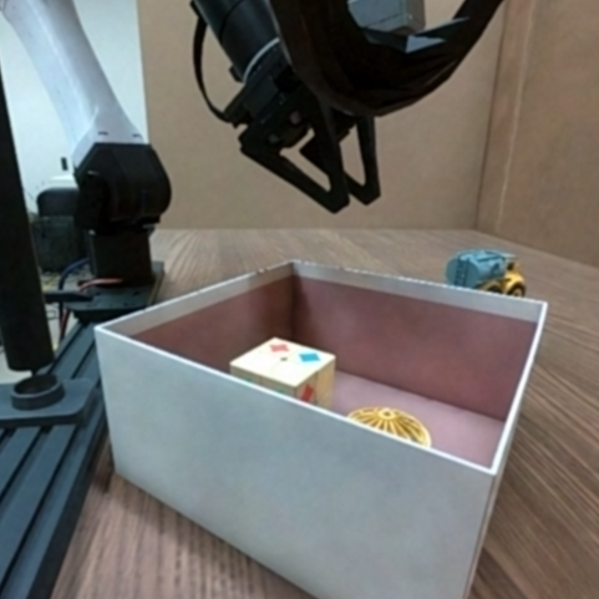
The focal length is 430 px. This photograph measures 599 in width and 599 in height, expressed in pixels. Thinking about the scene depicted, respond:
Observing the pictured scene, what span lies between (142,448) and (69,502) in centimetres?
4.0

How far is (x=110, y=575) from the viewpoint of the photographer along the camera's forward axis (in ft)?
0.597

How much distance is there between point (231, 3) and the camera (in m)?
0.307

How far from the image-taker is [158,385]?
0.645ft

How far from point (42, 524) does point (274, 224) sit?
0.929m

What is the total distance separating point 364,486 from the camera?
14.8 cm

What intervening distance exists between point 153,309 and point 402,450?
165mm

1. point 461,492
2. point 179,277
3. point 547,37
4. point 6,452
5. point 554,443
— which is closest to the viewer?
point 461,492

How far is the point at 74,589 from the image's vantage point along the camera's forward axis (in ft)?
0.575

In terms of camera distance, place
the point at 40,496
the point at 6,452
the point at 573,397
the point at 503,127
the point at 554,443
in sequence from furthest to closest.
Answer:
the point at 503,127 > the point at 573,397 > the point at 554,443 > the point at 6,452 > the point at 40,496

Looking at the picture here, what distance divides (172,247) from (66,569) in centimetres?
70.7

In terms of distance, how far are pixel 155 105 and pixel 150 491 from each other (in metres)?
0.918

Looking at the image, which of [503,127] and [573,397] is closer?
[573,397]

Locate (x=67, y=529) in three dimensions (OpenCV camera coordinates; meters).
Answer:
(-0.110, 0.110, 0.196)

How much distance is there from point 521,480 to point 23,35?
58.9 cm

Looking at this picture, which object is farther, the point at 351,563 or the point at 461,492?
the point at 351,563

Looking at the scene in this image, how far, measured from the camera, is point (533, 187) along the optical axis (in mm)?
925

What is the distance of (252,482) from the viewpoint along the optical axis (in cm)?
17.9

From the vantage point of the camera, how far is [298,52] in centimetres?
4.2

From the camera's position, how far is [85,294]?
1.386 feet

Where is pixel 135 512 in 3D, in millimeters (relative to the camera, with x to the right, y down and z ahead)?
(-86, 111, 216)

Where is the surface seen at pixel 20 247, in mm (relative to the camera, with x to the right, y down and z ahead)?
(-156, -29, 237)

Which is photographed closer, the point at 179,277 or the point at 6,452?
the point at 6,452
